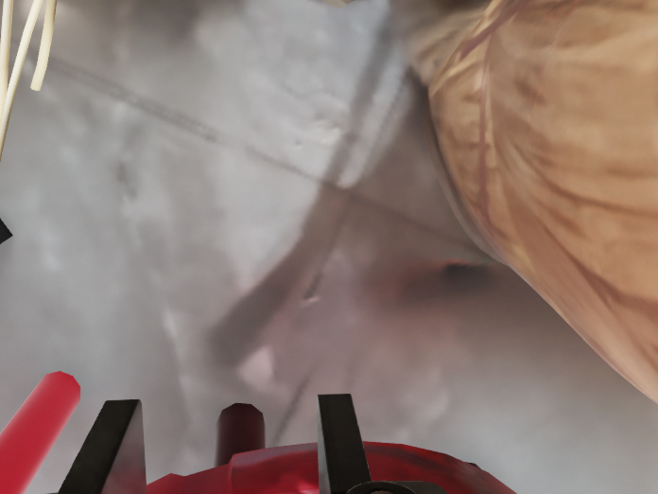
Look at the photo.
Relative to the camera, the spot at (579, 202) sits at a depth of 32.2 cm.
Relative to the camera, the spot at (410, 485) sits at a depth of 12.9 cm.
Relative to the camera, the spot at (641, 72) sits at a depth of 26.4 cm.
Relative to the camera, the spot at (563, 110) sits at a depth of 33.0 cm.
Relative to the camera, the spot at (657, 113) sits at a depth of 25.0 cm.
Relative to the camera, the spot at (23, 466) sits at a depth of 50.3 cm.
